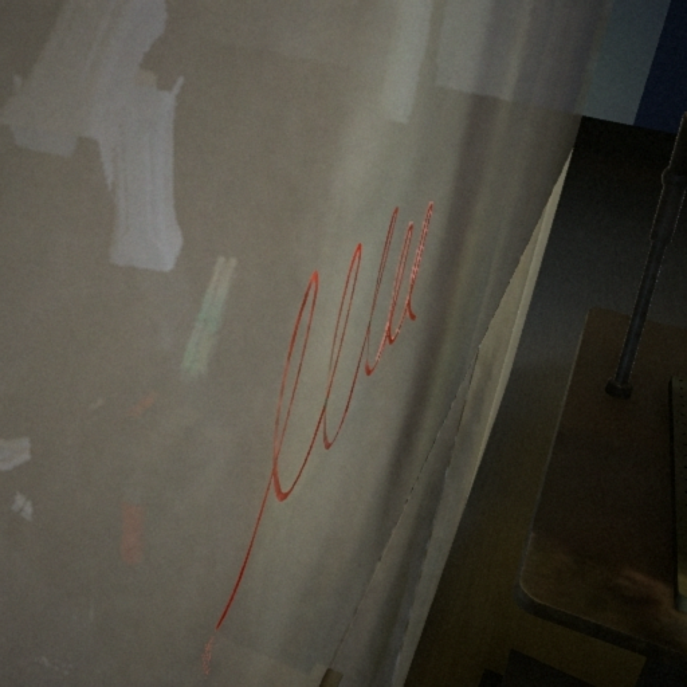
Q1. Would you say the spot at <252, 474> sits under 50 cm away from the camera?
A1. yes

Q2. Could you estimate how far the spot at <452, 569> is from the camera in cm?
A2. 193.7 cm

Q3. Which is farther from the spot the photo was taken from, the spot at <94, 384> or the spot at <325, 281>?
A3. the spot at <325, 281>

Q4. What's the range from the camera to the spot at <578, 537> in cm?
A4. 69.1 cm

Q5. Is the separation between the spot at <22, 354> and the camera under 20 cm?
A5. yes

Q6. Is the spot at <519, 99> more distant from the camera than 40 cm?
A6. yes

